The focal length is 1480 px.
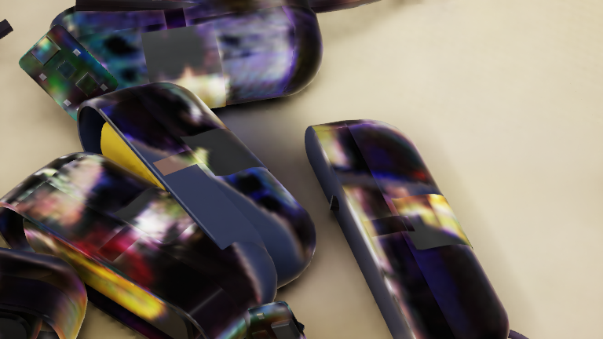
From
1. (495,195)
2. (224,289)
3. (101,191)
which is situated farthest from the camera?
(495,195)

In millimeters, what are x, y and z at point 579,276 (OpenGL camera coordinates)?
(90, -35, -481)

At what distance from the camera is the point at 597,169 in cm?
51.2

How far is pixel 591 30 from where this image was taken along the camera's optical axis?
0.56 meters

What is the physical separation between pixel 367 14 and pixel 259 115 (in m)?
0.07

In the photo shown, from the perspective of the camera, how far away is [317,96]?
21.07 inches

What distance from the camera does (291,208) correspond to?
1.551 feet

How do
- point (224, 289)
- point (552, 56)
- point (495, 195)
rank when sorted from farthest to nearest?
point (552, 56) > point (495, 195) > point (224, 289)

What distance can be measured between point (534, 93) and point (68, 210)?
0.583ft

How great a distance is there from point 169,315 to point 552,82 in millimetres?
179

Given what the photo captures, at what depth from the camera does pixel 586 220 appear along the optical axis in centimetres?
49.6

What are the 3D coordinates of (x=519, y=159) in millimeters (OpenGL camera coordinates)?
(76, 3, -515)

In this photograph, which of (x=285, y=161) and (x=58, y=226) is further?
(x=285, y=161)

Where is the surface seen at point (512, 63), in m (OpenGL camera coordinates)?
(0.078, 0.039, -0.546)

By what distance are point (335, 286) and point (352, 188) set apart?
3.3 centimetres

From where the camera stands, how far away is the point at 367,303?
1.555 ft

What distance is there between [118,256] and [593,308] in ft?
0.50

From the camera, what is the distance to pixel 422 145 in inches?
20.44

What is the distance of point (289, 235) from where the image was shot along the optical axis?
1.523 feet

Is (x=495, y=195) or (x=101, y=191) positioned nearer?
(x=101, y=191)

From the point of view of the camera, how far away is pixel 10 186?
0.51 m

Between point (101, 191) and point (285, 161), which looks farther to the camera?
point (285, 161)

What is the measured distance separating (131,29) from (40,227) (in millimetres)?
88
